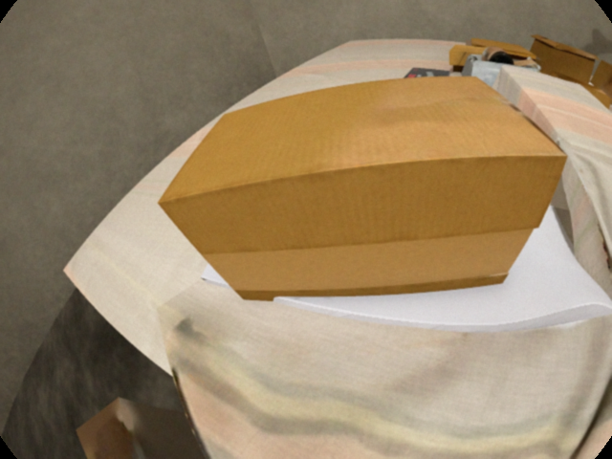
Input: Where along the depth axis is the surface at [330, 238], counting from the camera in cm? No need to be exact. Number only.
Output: 13
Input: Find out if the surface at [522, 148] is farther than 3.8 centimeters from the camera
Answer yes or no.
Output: Yes.
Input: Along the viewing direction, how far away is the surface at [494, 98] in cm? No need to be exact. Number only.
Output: 11
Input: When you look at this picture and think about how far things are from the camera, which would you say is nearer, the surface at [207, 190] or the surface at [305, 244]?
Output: surface at [207, 190]
